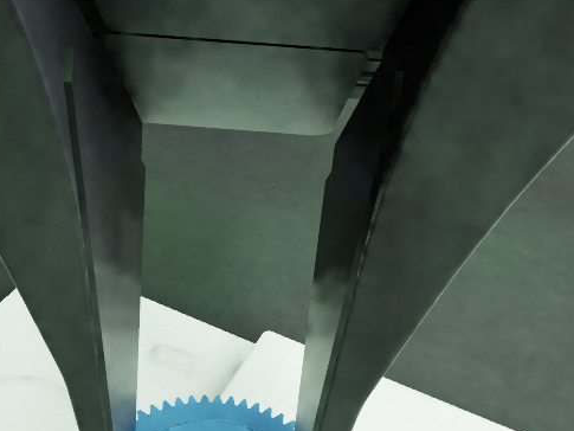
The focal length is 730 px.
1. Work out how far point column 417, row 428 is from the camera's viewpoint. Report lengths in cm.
approx. 26.7 cm
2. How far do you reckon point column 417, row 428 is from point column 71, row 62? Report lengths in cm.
approx. 21.6 cm
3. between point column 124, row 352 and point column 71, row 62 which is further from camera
point column 124, row 352
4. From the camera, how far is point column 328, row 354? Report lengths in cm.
approx. 11.3 cm
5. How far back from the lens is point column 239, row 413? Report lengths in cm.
approx. 17.2 cm
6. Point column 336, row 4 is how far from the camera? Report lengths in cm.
approx. 9.4 cm
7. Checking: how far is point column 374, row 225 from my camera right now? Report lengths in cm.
approx. 9.5 cm
